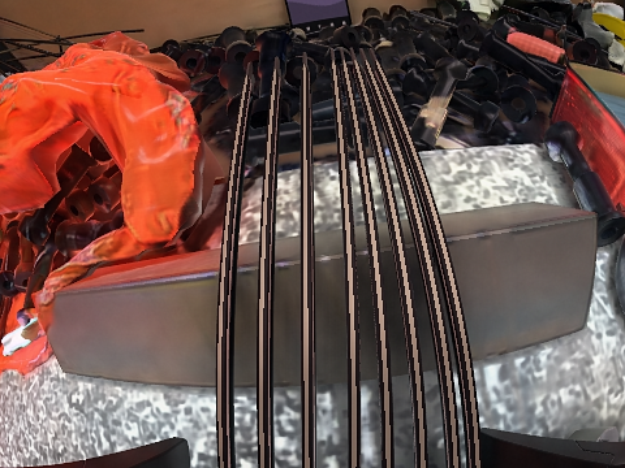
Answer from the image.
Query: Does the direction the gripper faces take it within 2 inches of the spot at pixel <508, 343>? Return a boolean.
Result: False
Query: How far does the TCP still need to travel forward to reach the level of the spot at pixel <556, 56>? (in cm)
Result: About 5.5 centimeters along the axis.
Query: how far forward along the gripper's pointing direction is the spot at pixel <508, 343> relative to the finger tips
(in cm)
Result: Estimated 1.8 centimeters.
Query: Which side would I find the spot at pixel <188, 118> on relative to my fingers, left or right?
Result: Left, that's it.
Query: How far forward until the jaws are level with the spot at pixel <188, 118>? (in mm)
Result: Close to 25 millimeters.
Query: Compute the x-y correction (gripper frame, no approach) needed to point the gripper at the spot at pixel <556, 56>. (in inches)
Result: It's 7.7 inches to the right and 8.9 inches up in the gripper's frame.
